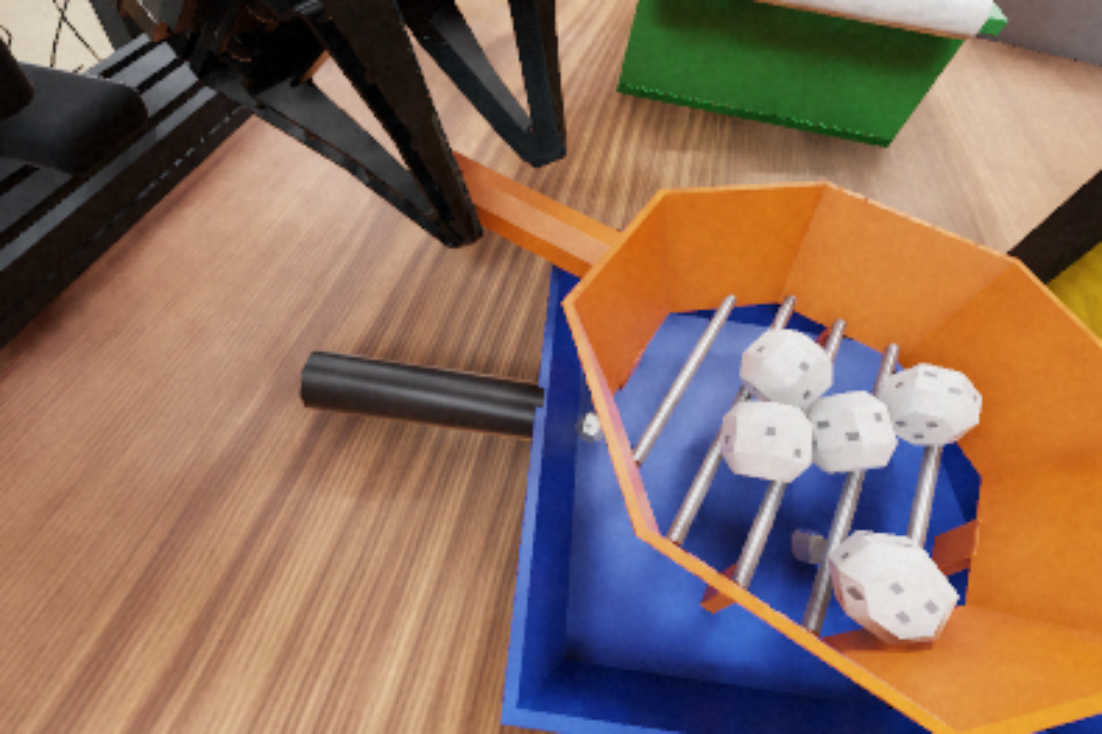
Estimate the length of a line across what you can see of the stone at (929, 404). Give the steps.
True span ≈ 2.2 cm
Edge pixels: (925, 443), (934, 365)
Apparent span = sqrt((934 - 925)^2 + (443 - 365)^2) = 79 px
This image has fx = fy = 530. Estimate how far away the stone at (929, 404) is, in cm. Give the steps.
Distance from the camera = focal length * true span / apparent span = 530 * 2.2 / 79 = 14.8 cm
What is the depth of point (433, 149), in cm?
12.8
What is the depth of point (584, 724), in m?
0.104
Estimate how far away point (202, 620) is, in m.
0.132
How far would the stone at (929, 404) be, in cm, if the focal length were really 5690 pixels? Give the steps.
Distance from the camera = focal length * true span / apparent span = 5690 * 2.2 / 79 = 158.5 cm
